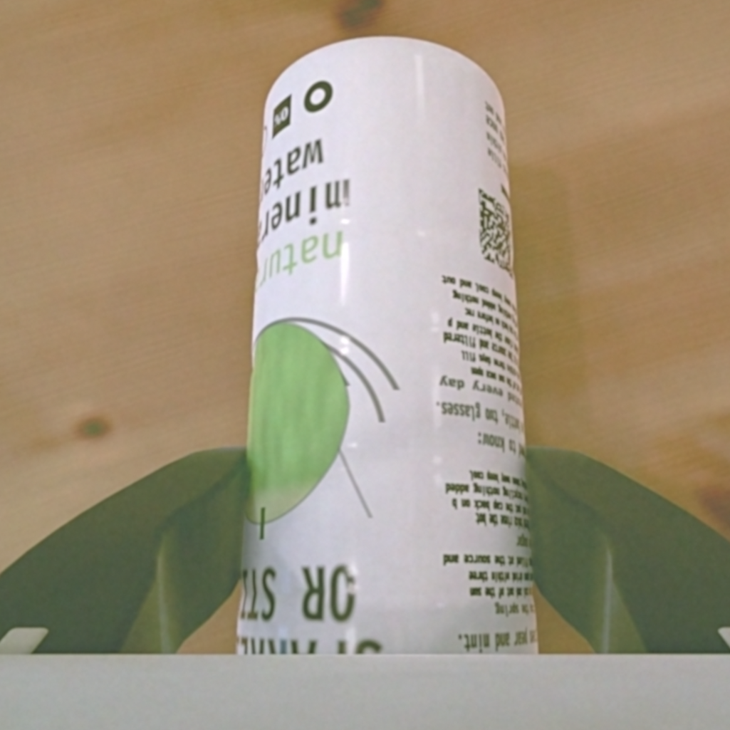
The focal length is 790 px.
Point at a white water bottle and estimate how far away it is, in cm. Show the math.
Position in the image: (397, 194)
Edges: (252, 345), (518, 345)
Size in pixels = 518 - 252 = 266 px
Real size ≈ 5.7 cm
Distance = focal length × real size / size in pixels = 790 × 5.7 / 266 = 16.9 cm
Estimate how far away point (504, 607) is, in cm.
14.5
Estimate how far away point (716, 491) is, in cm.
22.5
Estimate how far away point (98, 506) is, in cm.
13.7
